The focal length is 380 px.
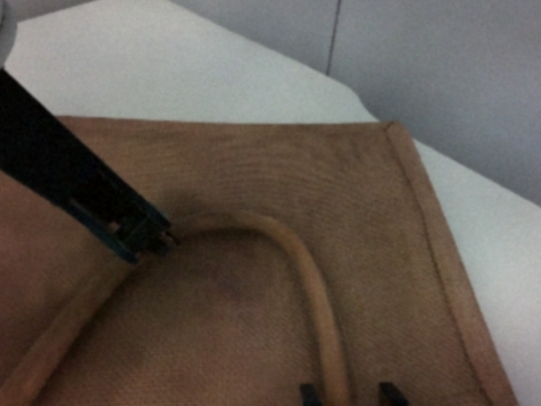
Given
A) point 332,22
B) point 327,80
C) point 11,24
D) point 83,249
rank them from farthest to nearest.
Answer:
point 327,80, point 332,22, point 83,249, point 11,24

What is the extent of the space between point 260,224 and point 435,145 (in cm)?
22.3

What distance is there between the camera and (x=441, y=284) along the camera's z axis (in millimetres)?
228

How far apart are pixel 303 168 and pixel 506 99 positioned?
0.571 feet

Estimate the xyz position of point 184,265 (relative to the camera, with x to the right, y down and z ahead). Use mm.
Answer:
(-56, 41, 241)

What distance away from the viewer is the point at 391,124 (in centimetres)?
32.8

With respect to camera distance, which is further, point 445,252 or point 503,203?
point 503,203

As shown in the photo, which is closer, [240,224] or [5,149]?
[5,149]

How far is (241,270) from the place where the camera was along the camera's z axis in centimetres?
24.4

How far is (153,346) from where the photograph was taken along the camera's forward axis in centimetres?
19.7

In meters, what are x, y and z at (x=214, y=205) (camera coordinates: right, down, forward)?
(-0.041, 0.002, 0.276)

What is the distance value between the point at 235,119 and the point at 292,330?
0.23 meters

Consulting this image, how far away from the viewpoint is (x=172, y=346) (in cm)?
19.9

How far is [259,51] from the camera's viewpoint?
47.1cm

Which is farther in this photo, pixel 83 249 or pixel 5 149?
pixel 83 249

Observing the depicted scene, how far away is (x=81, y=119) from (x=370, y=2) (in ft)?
0.90

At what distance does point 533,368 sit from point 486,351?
0.05 meters

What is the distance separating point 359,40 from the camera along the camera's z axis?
38.6 cm

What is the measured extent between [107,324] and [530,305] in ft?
0.87

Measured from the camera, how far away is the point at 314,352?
0.680 ft

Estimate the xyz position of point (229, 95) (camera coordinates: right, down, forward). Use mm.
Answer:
(-44, -113, 404)

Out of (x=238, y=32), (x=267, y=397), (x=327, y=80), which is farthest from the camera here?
(x=238, y=32)

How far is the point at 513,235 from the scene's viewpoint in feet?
0.95
